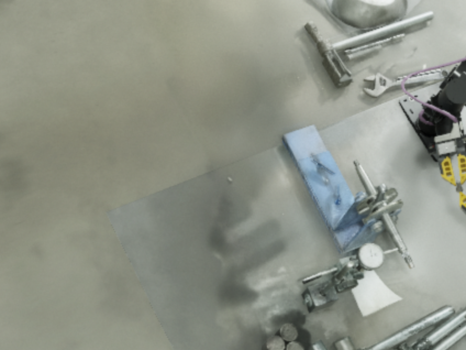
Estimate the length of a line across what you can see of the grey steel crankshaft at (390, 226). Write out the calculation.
True size ≈ 27.6 cm
Opposite edges: (354, 160), (413, 267)
Size in pixels = √((413 - 354)² + (267 - 160)²) = 122 px
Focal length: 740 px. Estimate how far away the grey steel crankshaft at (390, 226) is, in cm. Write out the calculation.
Distance from the camera = focal length × true size / size in pixels = 740 × 27.6 / 122 = 167.4 cm
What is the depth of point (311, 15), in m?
2.03
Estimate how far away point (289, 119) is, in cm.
191.1
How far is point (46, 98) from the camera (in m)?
1.83
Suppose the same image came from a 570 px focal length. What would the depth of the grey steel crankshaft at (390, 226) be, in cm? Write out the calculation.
Distance from the camera = focal length × true size / size in pixels = 570 × 27.6 / 122 = 129.0 cm
